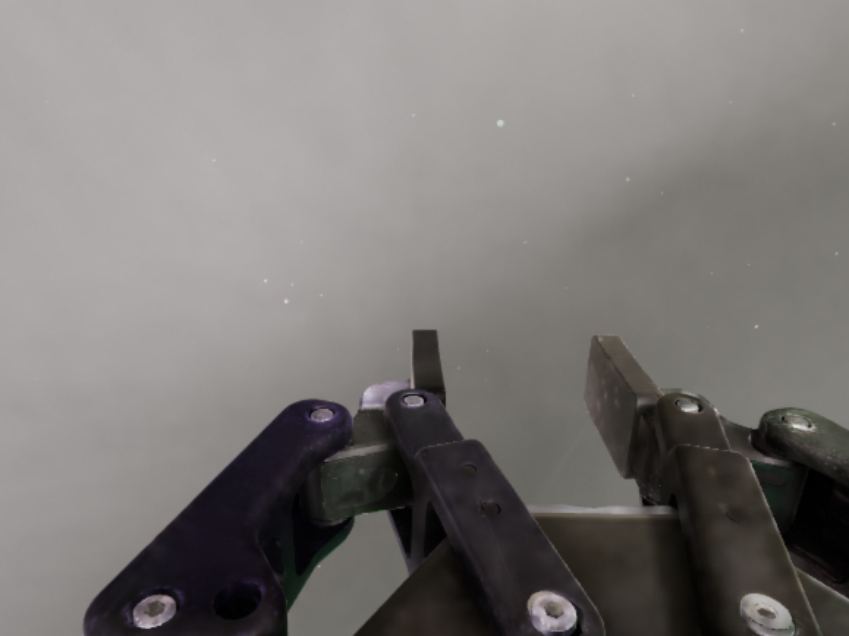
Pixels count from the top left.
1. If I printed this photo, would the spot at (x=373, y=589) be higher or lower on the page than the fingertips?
lower
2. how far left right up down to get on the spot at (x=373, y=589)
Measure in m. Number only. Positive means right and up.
(-0.048, -0.178)
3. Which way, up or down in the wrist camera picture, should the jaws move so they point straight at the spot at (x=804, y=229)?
up
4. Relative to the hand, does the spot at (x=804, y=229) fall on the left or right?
right
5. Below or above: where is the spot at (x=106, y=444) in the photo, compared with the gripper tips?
below
